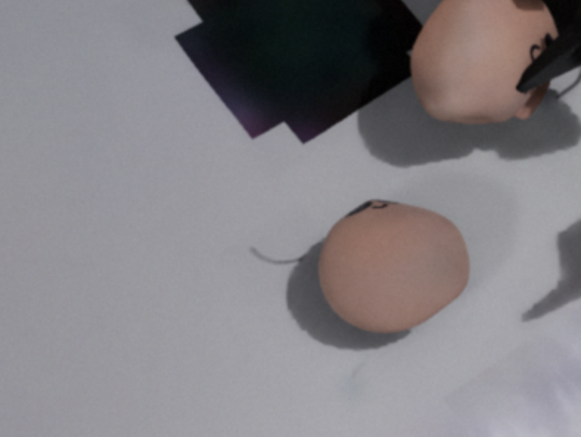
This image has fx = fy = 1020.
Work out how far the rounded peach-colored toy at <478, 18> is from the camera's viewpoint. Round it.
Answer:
0.62 m
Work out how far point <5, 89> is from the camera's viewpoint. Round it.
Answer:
0.76 m
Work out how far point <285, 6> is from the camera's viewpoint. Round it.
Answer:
0.77 m
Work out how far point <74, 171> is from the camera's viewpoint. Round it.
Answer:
0.73 m
